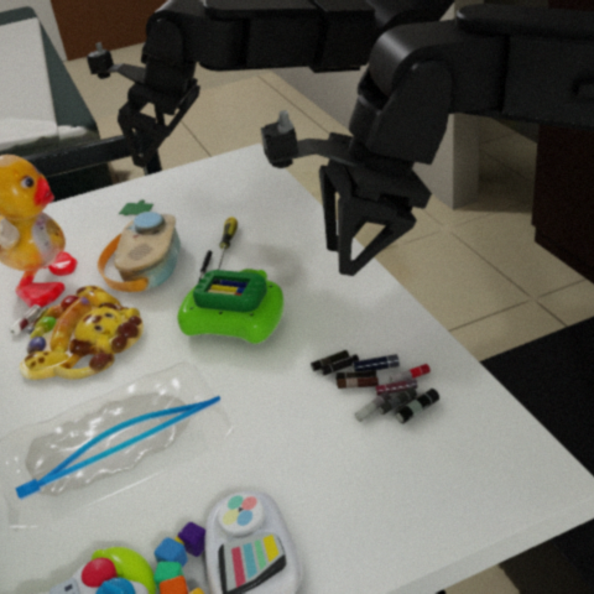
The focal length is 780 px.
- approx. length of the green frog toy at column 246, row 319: 121 mm.
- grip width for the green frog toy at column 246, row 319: 79 mm.
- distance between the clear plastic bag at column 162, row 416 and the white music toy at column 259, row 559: 160 mm.
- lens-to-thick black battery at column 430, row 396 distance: 780 mm.
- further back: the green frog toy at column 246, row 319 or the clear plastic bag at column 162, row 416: The green frog toy.
